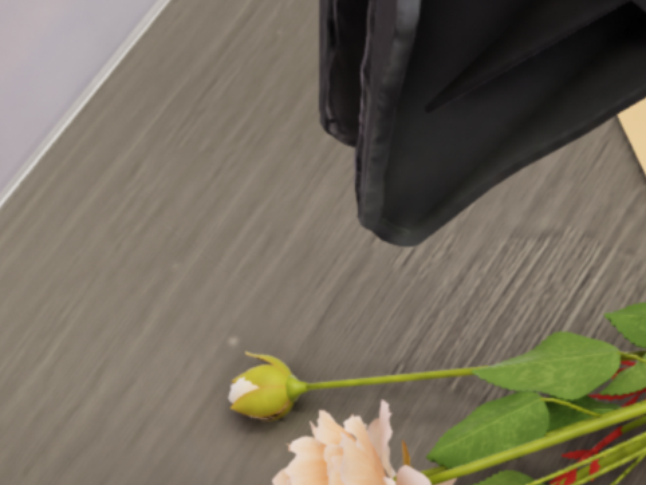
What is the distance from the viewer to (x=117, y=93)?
0.836m

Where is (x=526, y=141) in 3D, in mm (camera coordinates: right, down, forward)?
(41, -21, 369)

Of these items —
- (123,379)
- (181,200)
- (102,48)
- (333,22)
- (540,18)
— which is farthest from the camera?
(102,48)

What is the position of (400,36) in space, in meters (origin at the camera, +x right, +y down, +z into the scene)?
(0.014, -0.039, 0.339)

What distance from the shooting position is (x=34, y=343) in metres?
0.751

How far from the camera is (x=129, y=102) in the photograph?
2.718ft

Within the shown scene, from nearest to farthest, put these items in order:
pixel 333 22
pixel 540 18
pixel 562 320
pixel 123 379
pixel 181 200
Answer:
pixel 540 18
pixel 333 22
pixel 562 320
pixel 123 379
pixel 181 200

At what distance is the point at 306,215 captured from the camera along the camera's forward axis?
746 millimetres

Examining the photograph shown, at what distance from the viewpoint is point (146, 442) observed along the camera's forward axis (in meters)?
0.698

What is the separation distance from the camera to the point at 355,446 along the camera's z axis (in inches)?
21.38

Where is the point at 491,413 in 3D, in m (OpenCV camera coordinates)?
(0.054, 0.054, 0.578)

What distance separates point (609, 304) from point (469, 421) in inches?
4.33

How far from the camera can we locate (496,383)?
0.585 m

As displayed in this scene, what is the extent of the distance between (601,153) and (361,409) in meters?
0.142

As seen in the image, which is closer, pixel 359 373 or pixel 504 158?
pixel 504 158

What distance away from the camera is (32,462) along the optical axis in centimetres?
71.1

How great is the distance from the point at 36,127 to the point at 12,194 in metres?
0.061

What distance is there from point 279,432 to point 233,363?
4.1cm

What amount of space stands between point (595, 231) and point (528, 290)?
35 millimetres

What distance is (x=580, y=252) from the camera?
0.687 metres

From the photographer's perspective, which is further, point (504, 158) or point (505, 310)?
point (505, 310)

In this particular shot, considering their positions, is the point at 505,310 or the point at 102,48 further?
the point at 102,48

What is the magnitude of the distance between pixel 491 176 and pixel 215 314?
36.7 centimetres
